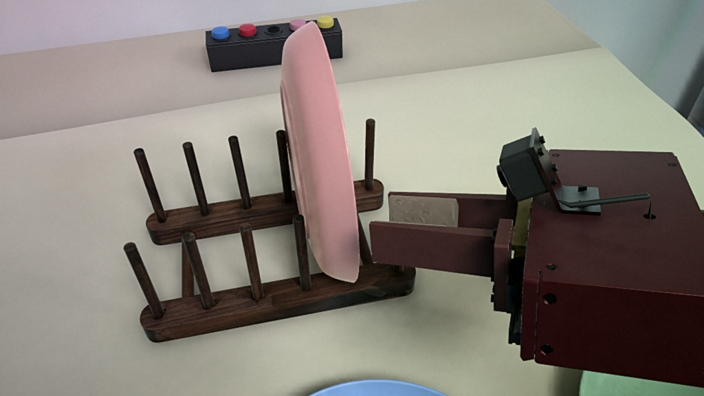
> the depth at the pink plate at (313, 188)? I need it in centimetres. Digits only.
33.8
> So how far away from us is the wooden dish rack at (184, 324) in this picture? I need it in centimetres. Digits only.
41.8
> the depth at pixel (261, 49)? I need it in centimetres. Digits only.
70.0
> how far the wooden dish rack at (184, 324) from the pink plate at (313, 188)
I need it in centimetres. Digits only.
16.5
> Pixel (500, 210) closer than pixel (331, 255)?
Yes.
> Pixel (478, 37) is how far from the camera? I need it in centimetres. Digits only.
76.8
